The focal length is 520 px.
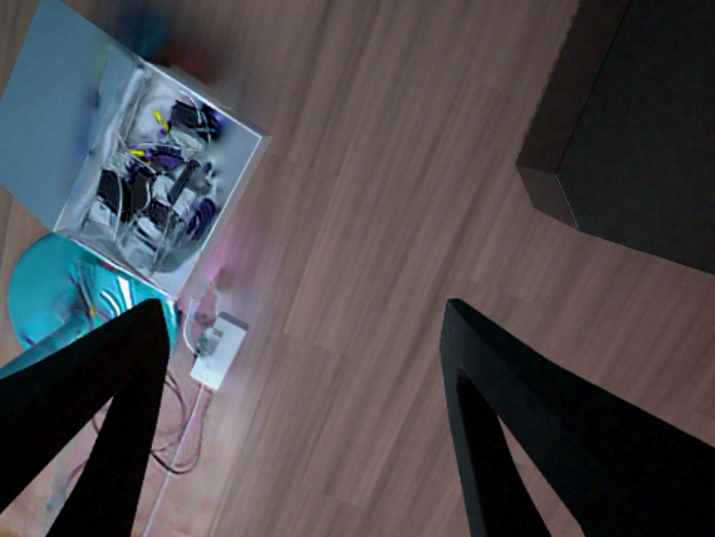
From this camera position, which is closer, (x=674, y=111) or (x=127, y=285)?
(x=674, y=111)

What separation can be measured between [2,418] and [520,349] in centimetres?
7.1

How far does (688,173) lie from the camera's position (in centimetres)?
72.5

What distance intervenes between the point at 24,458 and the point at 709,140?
84.5 centimetres

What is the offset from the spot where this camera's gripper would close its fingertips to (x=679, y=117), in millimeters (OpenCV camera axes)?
(431, -209, 594)

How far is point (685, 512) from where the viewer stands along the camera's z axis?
47 mm

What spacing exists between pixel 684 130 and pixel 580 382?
0.777 m

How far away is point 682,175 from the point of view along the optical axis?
72.6 centimetres

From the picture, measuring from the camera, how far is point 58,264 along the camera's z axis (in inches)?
39.54

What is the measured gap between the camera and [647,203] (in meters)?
0.737

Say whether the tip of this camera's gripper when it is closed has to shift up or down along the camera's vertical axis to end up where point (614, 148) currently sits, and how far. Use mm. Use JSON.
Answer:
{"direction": "up", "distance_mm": 172}

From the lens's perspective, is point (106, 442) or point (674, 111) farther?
point (674, 111)

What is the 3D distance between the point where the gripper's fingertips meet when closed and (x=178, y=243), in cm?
87.2

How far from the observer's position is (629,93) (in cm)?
70.0

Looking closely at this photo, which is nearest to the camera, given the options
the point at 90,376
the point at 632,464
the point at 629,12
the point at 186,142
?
the point at 632,464

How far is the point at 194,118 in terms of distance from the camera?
2.953 ft

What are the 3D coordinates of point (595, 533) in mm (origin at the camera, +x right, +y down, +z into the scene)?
(25, 28, 56)

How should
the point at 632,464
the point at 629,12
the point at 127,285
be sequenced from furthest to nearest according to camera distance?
the point at 127,285
the point at 629,12
the point at 632,464

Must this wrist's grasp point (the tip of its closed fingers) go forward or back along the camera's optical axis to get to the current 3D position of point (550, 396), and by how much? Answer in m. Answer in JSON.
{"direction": "back", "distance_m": 0.045}

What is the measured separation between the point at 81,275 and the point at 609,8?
3.303 feet

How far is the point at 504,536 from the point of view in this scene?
8.9cm

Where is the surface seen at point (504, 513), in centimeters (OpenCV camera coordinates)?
(2.5, 4.2, 9.1)

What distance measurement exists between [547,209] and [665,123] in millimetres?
204

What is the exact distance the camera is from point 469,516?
0.319ft

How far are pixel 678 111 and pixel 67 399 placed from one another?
2.668 feet

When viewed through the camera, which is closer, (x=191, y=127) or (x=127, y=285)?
(x=191, y=127)

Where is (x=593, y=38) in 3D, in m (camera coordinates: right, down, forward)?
(0.330, -0.324, 0.754)
